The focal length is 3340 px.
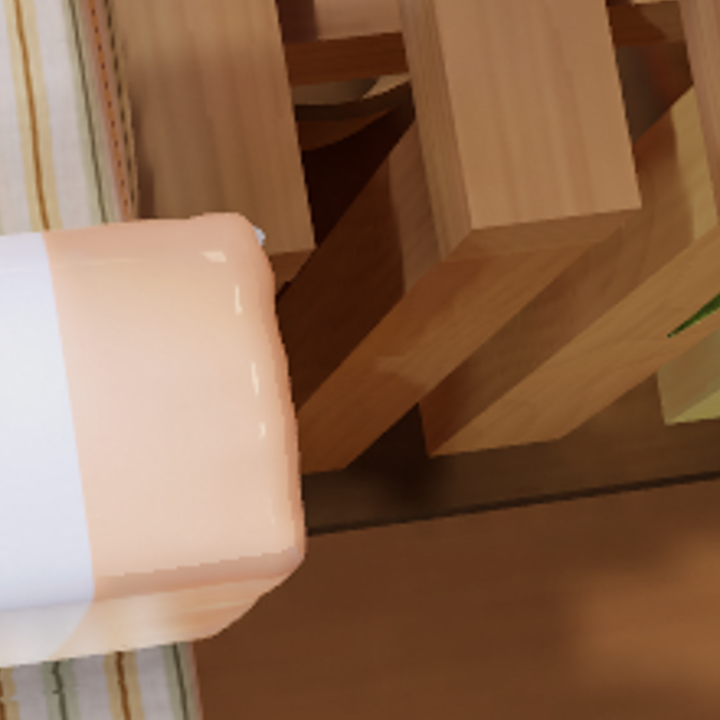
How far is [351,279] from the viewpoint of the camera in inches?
24.81

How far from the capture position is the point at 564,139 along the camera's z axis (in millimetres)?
540

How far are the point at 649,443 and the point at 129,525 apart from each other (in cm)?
42.5

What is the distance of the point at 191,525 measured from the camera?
0.41m

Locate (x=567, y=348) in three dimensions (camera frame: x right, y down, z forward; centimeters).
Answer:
(4.2, -0.2, 67.7)

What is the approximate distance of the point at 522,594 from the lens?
32.10 inches

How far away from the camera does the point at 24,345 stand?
16.02 inches

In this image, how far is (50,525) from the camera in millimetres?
403

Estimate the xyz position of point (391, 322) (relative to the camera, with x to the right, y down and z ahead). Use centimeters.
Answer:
(0.6, -0.7, 61.3)

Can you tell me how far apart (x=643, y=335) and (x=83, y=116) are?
20.2cm

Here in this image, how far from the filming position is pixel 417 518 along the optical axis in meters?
0.82

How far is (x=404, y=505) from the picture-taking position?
0.80 metres

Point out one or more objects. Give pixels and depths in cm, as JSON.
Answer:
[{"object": "orange tissue pack", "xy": [152, 450], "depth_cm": 40.6}]
